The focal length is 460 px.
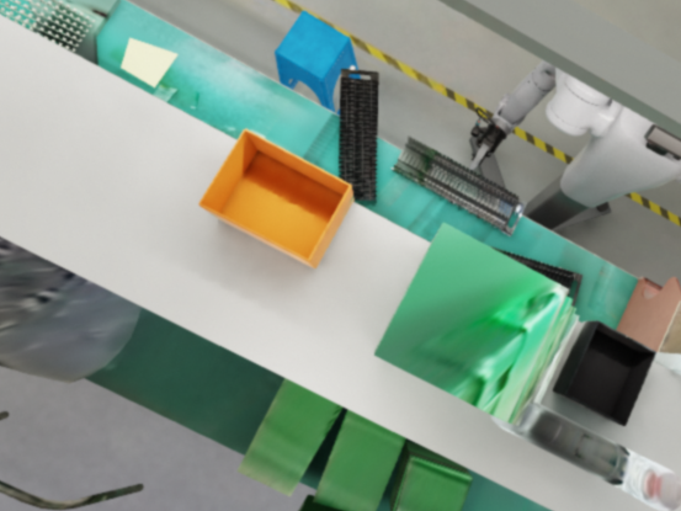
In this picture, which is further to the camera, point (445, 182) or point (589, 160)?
point (445, 182)

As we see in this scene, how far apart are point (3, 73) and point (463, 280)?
3.487ft

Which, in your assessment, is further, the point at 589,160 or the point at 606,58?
the point at 589,160

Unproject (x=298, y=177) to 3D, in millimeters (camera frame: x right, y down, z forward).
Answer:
(-75, -167, 1068)

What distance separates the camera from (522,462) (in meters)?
0.923

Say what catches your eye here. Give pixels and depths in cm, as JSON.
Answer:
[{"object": "slotted rack", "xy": [434, 177], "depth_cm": 150.7}, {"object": "blue plastic stool", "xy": [319, 64], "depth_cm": 193.0}, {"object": "yellow paper note", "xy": [147, 57], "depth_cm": 167.9}, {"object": "black bin", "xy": [618, 379], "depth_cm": 92.6}, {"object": "black rack", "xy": [355, 118], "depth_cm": 156.1}, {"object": "orange storage box", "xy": [287, 222], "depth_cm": 105.3}]

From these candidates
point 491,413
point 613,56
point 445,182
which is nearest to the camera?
point 613,56

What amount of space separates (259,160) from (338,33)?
1.115m

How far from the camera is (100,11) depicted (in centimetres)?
169.8

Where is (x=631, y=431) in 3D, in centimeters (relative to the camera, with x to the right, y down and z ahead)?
(66.9, 40.5, 90.9)

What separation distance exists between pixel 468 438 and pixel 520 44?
77.1 cm

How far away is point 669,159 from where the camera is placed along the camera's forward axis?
92.4 centimetres

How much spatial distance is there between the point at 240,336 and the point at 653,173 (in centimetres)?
102.4

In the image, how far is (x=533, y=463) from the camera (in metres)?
0.920

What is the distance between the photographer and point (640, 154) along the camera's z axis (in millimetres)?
955

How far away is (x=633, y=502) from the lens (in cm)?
88.3

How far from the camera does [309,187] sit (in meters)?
1.062

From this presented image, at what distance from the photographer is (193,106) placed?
1.639 meters
